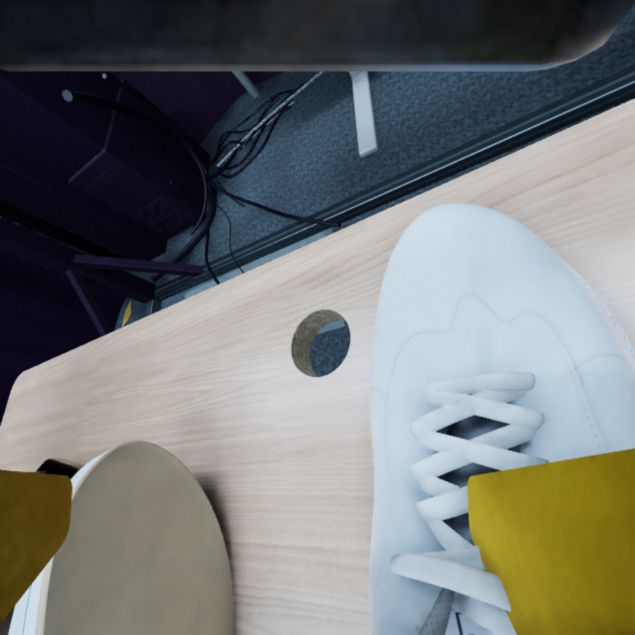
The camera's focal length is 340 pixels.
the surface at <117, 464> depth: 20.5 cm
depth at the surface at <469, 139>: 92.9 cm
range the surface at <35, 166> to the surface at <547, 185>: 159.1 cm
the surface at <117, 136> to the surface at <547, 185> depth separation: 104.0 cm
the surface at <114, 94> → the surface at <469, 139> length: 126.4 cm
